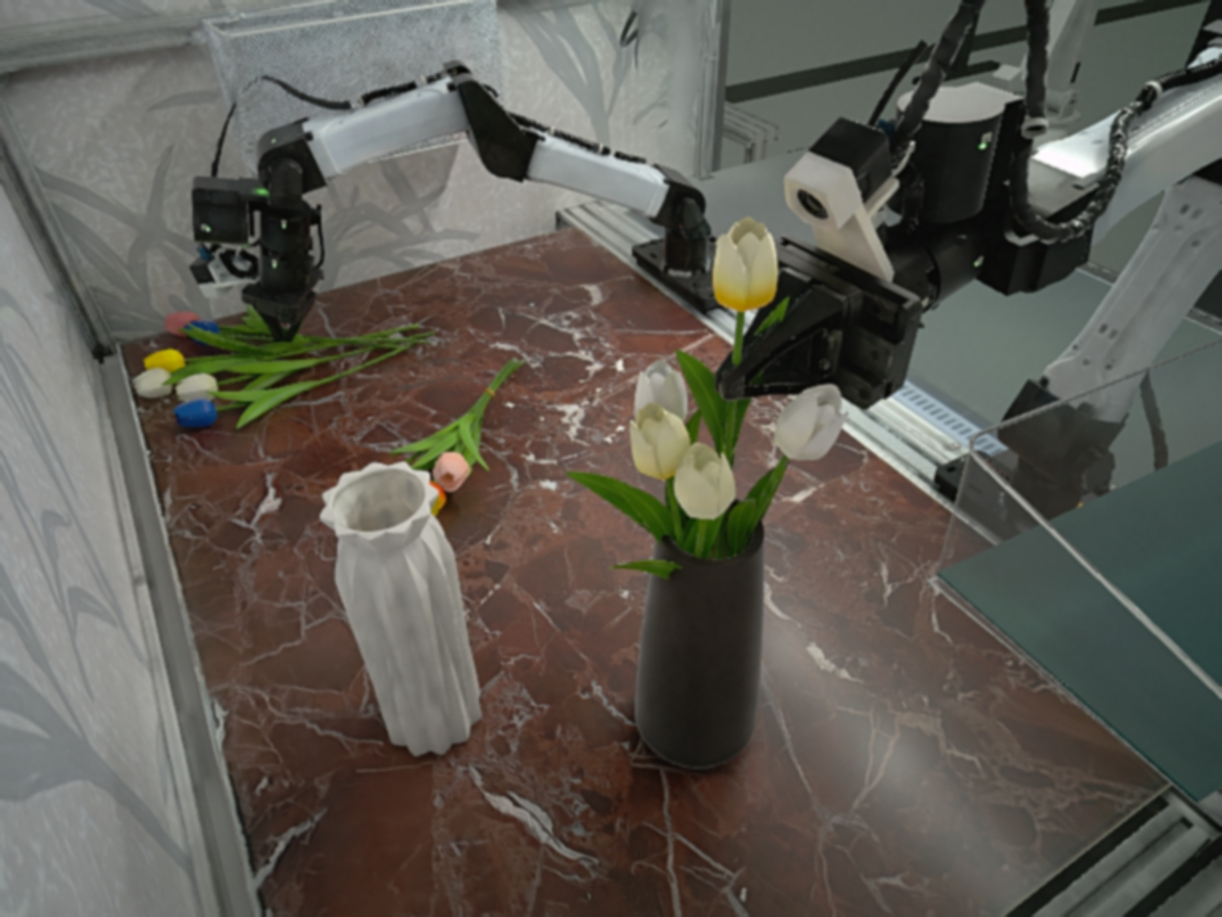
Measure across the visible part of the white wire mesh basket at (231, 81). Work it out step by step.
Actual span ≈ 35.6 cm
Edge pixels: (224, 97), (499, 52)
Span in the image = √((499 - 224)² + (97 - 52)²) = 279 px
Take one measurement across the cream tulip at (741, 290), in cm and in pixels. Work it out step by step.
Actual span ≈ 3.0 cm
Edge pixels: (714, 290), (776, 290)
Span in the image = 776 - 714 = 62 px
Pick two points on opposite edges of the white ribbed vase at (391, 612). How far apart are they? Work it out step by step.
Actual span ≈ 7.8 cm
Edge pixels: (350, 623), (461, 595)
Span in the image = √((461 - 350)² + (623 - 595)²) = 114 px
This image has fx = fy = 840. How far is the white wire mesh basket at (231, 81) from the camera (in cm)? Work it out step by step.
Depth = focal length × actual span / span in the image = 840 × 35.6 / 279 = 107.2 cm
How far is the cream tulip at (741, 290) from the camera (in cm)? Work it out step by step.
Depth = focal length × actual span / span in the image = 840 × 3.0 / 62 = 40.6 cm
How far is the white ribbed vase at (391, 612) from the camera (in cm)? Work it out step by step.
Depth = focal length × actual span / span in the image = 840 × 7.8 / 114 = 57.5 cm
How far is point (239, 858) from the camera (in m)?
0.599
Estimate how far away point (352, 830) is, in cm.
61.5
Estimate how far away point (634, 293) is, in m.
1.222
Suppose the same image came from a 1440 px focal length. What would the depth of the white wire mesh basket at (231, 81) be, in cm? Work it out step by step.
Depth = focal length × actual span / span in the image = 1440 × 35.6 / 279 = 183.7 cm
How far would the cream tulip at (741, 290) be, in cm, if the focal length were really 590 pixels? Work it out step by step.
Depth = focal length × actual span / span in the image = 590 × 3.0 / 62 = 28.5 cm
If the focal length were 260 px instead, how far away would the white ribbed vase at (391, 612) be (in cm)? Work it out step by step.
Depth = focal length × actual span / span in the image = 260 × 7.8 / 114 = 17.8 cm
